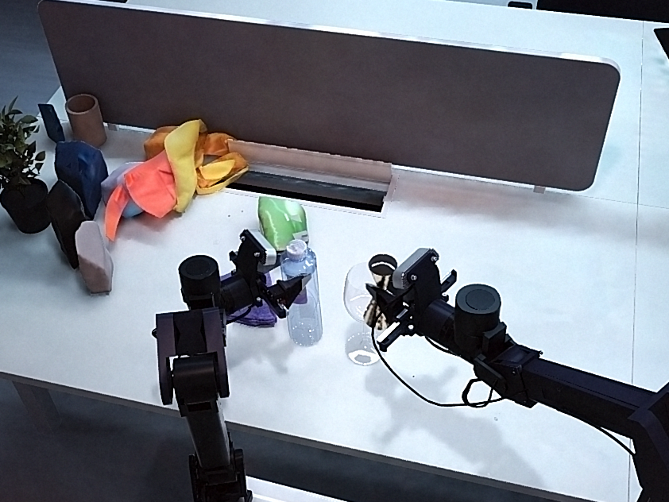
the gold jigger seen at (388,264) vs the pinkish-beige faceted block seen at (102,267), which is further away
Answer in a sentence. The farther one is the pinkish-beige faceted block.
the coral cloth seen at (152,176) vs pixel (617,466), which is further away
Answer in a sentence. The farther one is the coral cloth seen at (152,176).
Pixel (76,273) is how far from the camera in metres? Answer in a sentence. I'd say 1.73 m.
